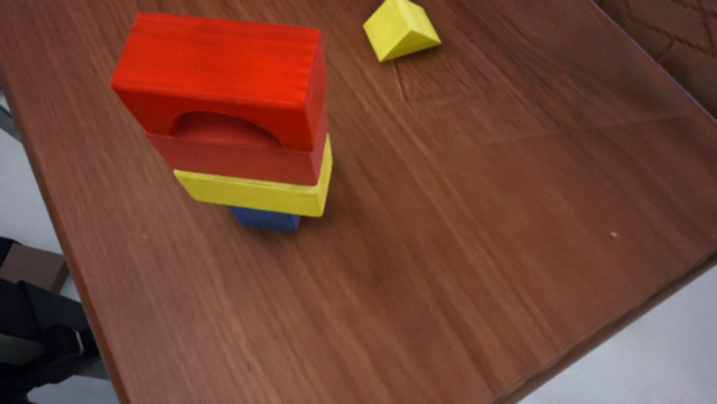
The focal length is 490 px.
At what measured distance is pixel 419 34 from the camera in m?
0.28

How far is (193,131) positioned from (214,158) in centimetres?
1.4

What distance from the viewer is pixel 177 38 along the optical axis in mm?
153

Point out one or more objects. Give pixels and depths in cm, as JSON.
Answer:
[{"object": "red arch block", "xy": [269, 91], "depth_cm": 14.4}, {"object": "yellow triangular block", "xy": [404, 18], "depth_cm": 28.2}]

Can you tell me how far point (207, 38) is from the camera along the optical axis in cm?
15.2

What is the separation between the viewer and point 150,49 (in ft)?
0.50

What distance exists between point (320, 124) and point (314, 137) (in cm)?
2.4

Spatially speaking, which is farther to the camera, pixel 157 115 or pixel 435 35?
pixel 435 35

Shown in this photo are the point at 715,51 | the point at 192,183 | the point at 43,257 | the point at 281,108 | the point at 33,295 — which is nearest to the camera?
the point at 281,108

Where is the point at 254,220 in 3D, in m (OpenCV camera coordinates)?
(-0.051, 0.009, 0.244)

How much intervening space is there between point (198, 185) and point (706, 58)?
291 millimetres

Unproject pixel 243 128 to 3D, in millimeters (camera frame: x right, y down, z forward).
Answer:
(-40, -26, 174)

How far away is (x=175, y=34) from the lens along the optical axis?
0.15m

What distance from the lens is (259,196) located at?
0.688 feet

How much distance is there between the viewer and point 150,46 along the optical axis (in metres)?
0.15

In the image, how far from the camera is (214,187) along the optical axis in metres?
0.21

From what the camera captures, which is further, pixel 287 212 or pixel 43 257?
pixel 43 257
